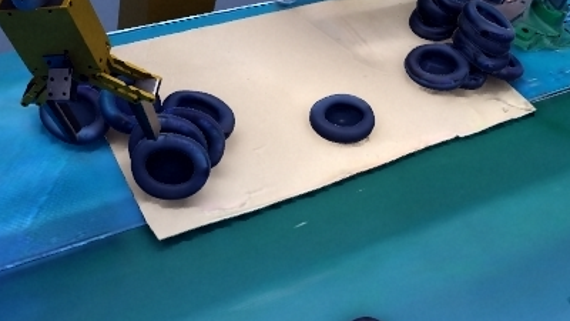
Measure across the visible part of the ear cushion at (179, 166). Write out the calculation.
Real size ≈ 9.8 cm
Edges: (131, 166), (210, 166)
Size in pixels = 210 - 131 = 79 px
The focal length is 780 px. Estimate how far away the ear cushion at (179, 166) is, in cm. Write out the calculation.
Depth = focal length × real size / size in pixels = 780 × 9.8 / 79 = 96.8 cm
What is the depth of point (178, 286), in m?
0.913
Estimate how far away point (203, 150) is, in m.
0.963
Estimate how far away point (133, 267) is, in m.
0.920
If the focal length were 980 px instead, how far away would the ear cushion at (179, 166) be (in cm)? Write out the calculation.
Depth = focal length × real size / size in pixels = 980 × 9.8 / 79 = 121.6 cm
